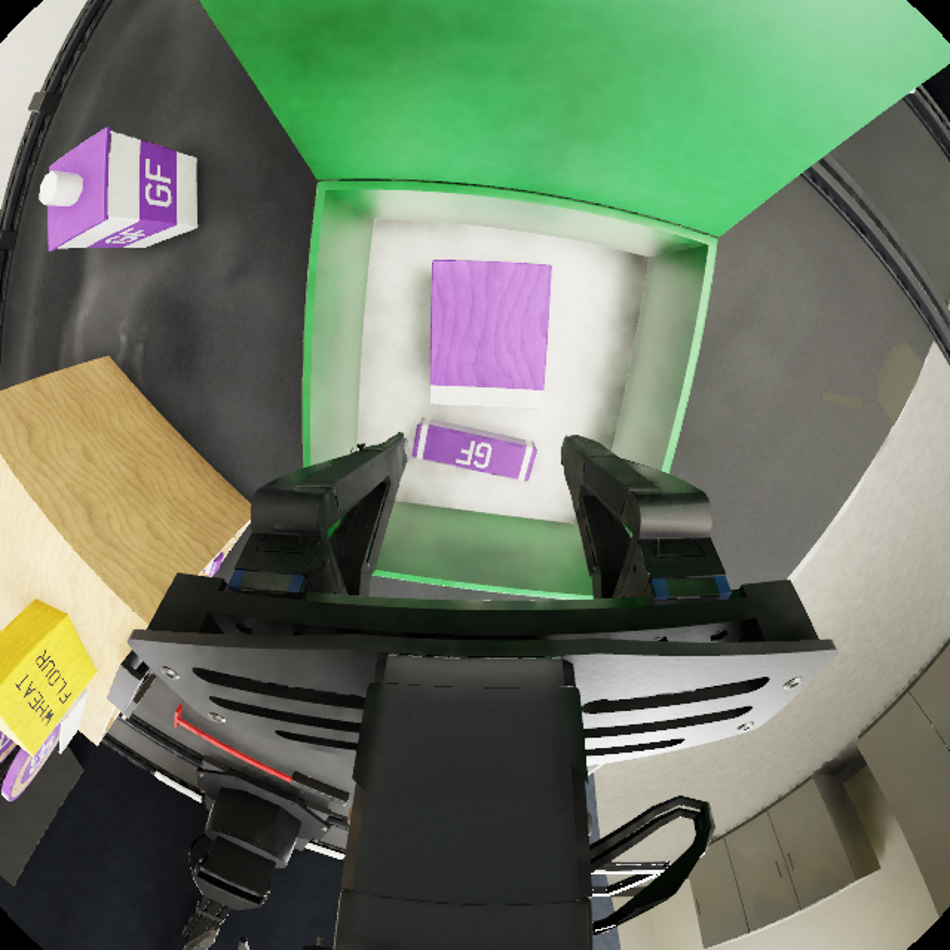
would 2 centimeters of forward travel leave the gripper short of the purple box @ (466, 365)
yes
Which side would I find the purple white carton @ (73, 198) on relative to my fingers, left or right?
left
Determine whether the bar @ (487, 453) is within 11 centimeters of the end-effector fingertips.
yes
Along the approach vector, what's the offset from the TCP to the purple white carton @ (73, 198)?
3.3 centimeters
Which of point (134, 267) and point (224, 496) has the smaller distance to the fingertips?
point (224, 496)
